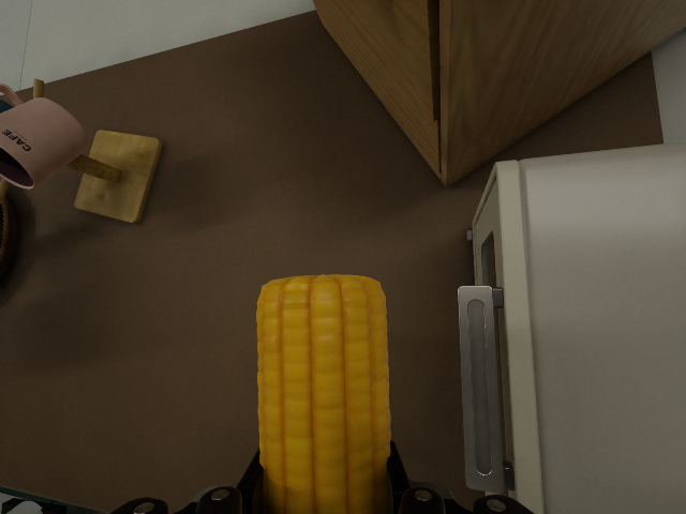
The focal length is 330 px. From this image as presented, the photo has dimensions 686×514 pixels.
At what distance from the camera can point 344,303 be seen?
0.361ft

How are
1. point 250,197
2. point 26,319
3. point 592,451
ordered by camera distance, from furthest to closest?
point 26,319
point 250,197
point 592,451

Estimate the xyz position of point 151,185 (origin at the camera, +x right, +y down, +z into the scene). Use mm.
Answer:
(-335, -125, 571)

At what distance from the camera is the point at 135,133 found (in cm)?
59.9

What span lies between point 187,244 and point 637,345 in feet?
1.807

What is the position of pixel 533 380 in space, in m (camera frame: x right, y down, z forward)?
(0.114, 0.074, 0.195)

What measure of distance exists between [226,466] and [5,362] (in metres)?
0.512

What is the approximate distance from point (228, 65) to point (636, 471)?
0.681m

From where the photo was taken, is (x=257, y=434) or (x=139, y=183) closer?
(x=257, y=434)

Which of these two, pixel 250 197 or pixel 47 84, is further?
pixel 47 84

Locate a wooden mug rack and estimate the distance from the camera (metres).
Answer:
[102,189], 0.589 metres

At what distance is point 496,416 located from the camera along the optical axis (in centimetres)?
20.7

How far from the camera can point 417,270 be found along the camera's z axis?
0.421 meters

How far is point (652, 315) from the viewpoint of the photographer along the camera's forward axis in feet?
0.600

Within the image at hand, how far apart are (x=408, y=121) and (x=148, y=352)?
52.3 centimetres

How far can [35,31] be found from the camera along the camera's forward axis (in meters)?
0.732

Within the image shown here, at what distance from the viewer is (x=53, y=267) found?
617 mm

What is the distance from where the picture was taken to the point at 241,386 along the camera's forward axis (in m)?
0.472

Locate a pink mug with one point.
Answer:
[30, 157]
